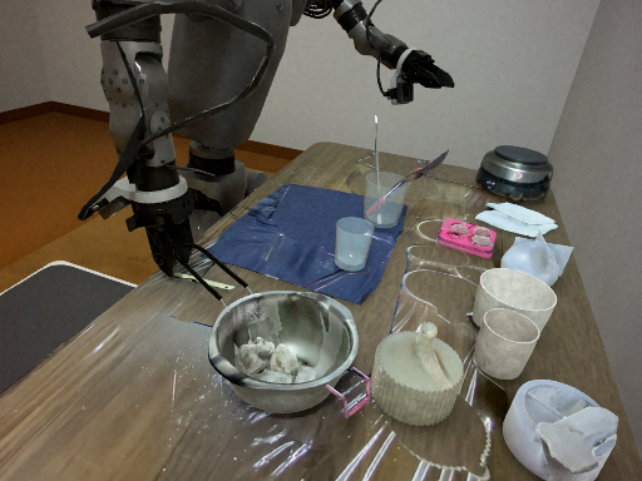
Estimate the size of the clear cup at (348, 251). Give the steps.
Actual size ≈ 7.5 cm
Edge pixels: (344, 269), (357, 218)
Apparent size = √((357 − 344)² + (269 − 218)²) = 53 px
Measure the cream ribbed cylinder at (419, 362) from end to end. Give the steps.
Actual size ≈ 9.5 cm
Edge pixels: (407, 423), (428, 322)
Apparent size = √((428 − 407)² + (423 − 322)²) = 103 px
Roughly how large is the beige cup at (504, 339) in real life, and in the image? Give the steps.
Actual size ≈ 7.5 cm
Edge pixels: (489, 375), (517, 312)
Apparent size = √((517 − 489)² + (375 − 312)²) = 69 px
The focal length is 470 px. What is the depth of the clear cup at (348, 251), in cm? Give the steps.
Depth = focal length × actual size ÷ apparent size = 470 × 7.5 ÷ 53 = 66.5 cm
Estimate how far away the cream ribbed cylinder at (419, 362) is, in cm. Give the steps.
Depth = focal length × actual size ÷ apparent size = 470 × 9.5 ÷ 103 = 43.3 cm
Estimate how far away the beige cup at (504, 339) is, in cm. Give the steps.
Depth = focal length × actual size ÷ apparent size = 470 × 7.5 ÷ 69 = 51.1 cm
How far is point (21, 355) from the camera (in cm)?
79.6
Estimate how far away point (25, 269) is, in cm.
179.6
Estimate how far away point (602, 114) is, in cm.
180.4
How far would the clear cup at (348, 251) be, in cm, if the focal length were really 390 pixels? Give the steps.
Depth = focal length × actual size ÷ apparent size = 390 × 7.5 ÷ 53 = 55.2 cm
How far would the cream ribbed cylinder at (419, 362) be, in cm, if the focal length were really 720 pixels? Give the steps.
Depth = focal length × actual size ÷ apparent size = 720 × 9.5 ÷ 103 = 66.4 cm
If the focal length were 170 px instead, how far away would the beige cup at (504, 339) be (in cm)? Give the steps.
Depth = focal length × actual size ÷ apparent size = 170 × 7.5 ÷ 69 = 18.5 cm
